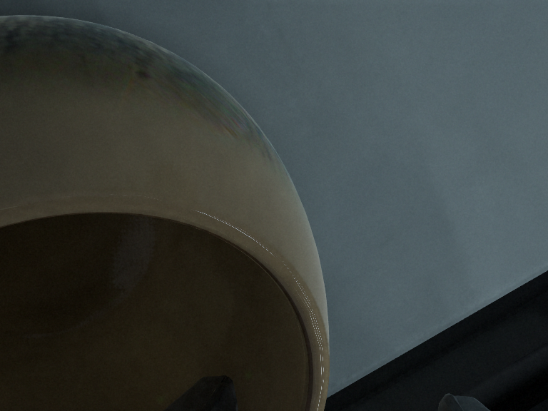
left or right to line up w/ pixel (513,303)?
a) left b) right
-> b
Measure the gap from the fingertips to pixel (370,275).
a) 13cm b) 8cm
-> a
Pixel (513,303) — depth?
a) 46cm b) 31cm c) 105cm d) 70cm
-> b
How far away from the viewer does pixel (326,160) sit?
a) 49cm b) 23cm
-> b
